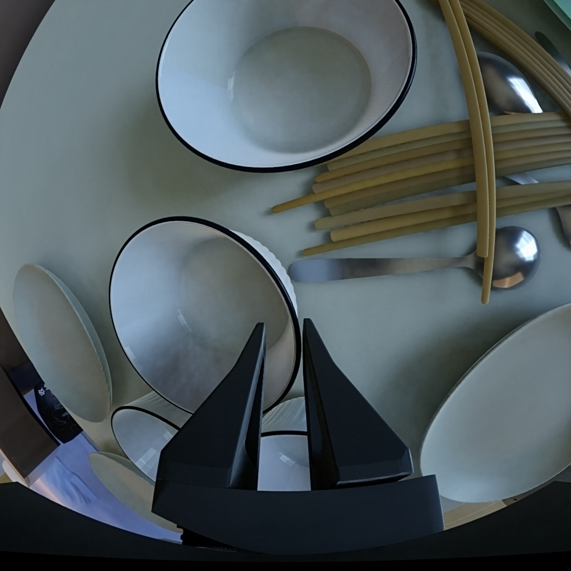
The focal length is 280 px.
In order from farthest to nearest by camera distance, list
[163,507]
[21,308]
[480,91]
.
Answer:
[21,308]
[480,91]
[163,507]

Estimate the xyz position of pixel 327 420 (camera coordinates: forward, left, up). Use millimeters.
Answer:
(67, -11, -35)

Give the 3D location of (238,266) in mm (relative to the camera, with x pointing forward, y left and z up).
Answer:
(171, 28, 12)

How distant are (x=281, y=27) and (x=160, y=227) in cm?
13.4

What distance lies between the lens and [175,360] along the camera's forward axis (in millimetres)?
172

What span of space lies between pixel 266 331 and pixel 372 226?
0.299 ft

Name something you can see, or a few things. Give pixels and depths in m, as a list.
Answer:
- cream plate (53,322): 0.253 m
- metal spoon (324,271): 0.162 m
- wooden chopstick (392,232): 0.144 m

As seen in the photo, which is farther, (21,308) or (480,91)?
(21,308)

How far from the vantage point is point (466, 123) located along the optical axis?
11.3 cm

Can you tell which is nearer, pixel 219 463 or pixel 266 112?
pixel 219 463

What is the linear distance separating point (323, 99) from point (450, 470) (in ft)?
0.919

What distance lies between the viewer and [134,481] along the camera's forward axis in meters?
0.325

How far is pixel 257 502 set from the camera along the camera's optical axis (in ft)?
0.165

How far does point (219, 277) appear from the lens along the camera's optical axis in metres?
0.176

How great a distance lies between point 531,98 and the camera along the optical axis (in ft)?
0.309

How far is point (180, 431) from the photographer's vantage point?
2.56 inches

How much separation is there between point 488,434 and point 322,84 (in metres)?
0.270

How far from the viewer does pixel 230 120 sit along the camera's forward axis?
0.456 ft
